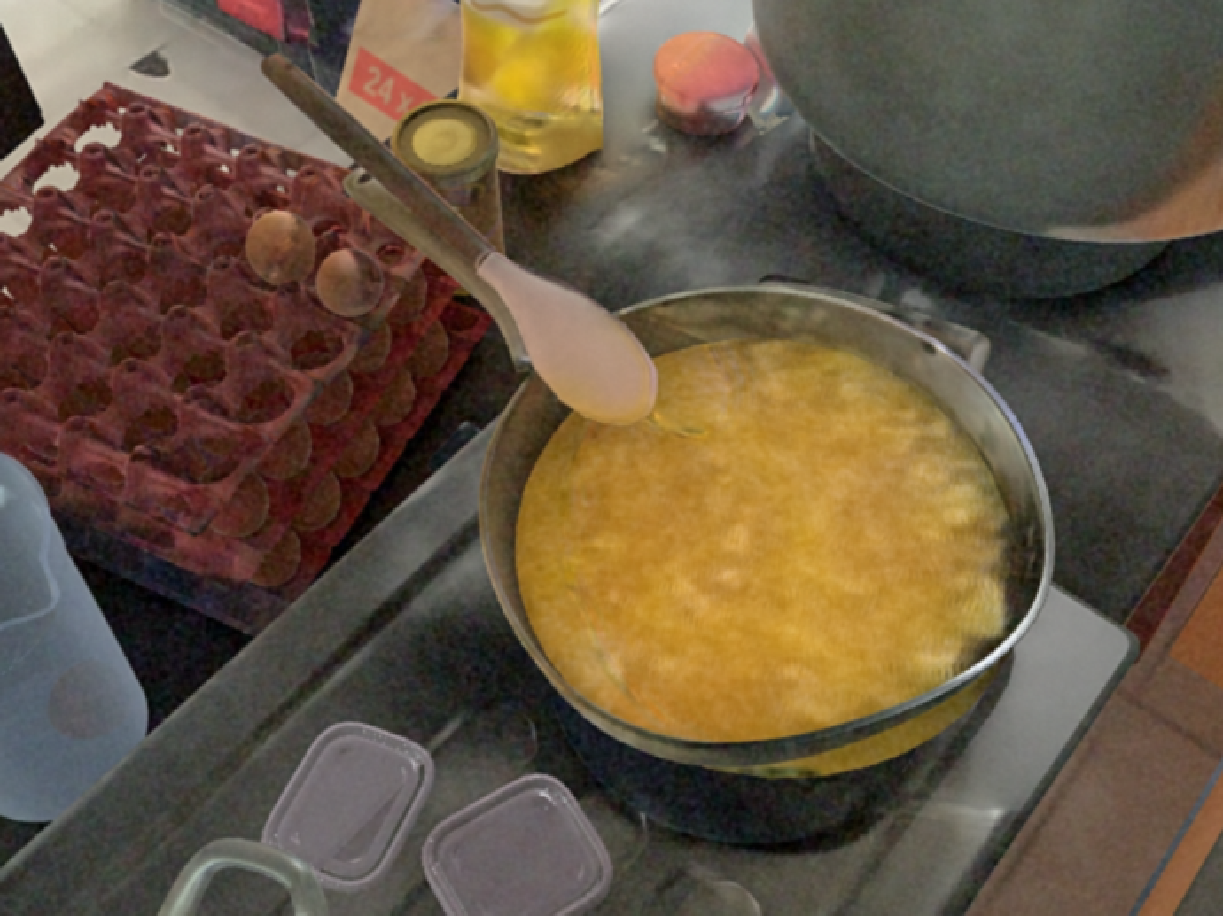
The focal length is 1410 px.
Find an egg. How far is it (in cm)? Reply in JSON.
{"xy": [282, 243], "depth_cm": 88.4}
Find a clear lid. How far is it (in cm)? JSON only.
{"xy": [539, 821], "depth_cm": 72.4}
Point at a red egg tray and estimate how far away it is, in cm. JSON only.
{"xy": [45, 399], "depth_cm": 85.2}
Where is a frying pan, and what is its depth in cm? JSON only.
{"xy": [810, 310], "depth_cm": 80.7}
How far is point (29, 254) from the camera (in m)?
0.922
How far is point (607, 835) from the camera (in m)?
0.722
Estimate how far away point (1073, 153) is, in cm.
87.1
